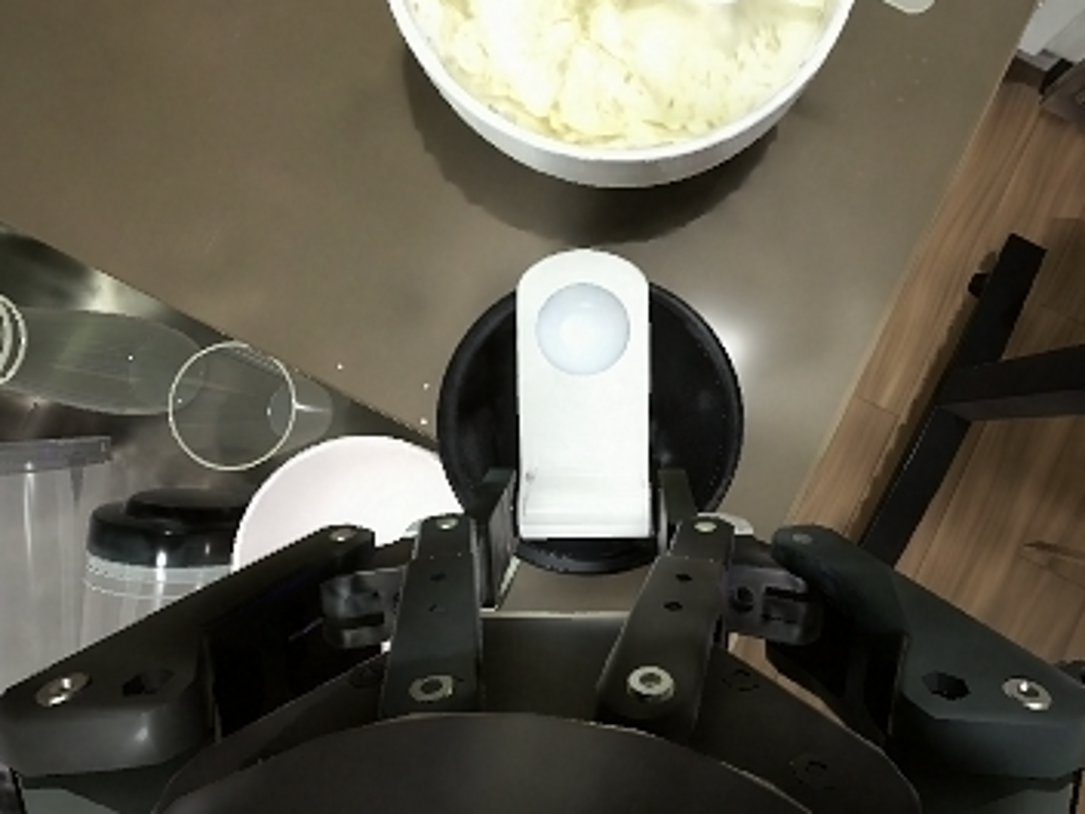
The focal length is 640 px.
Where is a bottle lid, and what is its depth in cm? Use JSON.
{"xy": [570, 397], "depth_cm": 16.6}
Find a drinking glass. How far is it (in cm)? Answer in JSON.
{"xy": [256, 403], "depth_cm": 44.9}
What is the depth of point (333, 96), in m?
0.28
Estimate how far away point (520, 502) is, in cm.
16.4
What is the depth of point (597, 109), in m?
0.23
